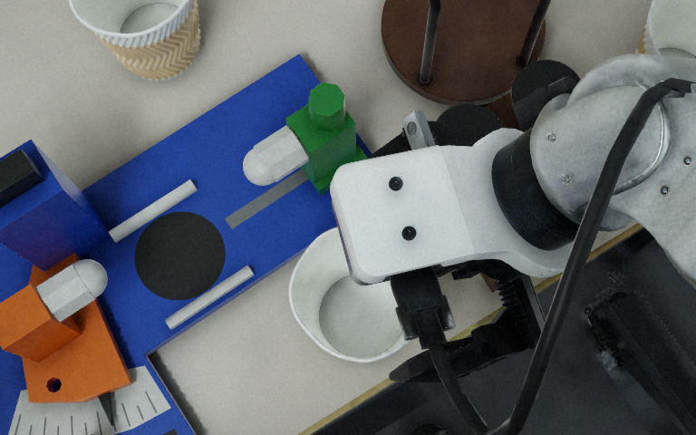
Find out if the point at (252, 109) is farther than 100cm from the camera
Return a boolean.
false

How far away from the viewer does the point at (190, 4) sit? Measure in centimeters. Round it.
56

Estimate the distance between the camera and the white rounded peg at (66, 294). Measure in centimeters. Round it.
51

The point at (278, 400) — depth? Measure in centimeters. Round it.
57

What depth would a depth sensor at the camera report for the point at (623, 326)? Measure in centimeters. Round it.
124

What's the camera depth reading for the point at (21, 43)? Measure in centimeters. Round it.
64

Does the point at (160, 196) sit beyond the 80cm mark from the camera? Return a boolean.
false

For this image, determine the depth of the point at (100, 361). Measure in centimeters. Round it.
56

